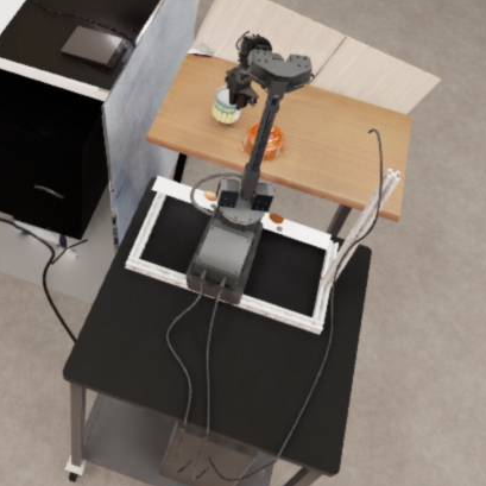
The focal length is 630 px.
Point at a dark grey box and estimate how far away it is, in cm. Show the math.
Position in the image: (80, 43)
Edge pixels: (70, 37), (121, 59)
Size in the image = sqrt((121 - 70)^2 + (59 - 37)^2) = 56 px
Real size ≈ 14.0 cm
Distance = focal length * real size / size in the image = 630 * 14.0 / 56 = 157.5 cm
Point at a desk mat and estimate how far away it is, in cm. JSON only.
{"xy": [37, 27], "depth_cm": 161.6}
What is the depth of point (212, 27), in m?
1.59
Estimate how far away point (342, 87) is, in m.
1.60
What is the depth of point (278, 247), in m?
1.36
